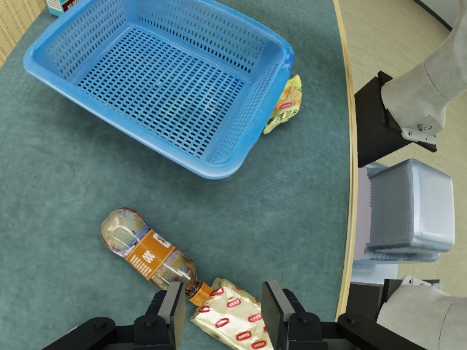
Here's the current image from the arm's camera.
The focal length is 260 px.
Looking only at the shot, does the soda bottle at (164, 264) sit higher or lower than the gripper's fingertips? higher
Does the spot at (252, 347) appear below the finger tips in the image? yes
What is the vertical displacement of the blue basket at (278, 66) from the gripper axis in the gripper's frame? 0.219 m up
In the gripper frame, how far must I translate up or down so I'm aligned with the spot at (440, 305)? 0.153 m down
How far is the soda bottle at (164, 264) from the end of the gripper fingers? 0.184 m
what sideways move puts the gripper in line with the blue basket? 0.090 m to the right
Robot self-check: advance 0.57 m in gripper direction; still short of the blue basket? no
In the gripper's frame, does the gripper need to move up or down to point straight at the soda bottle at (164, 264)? down
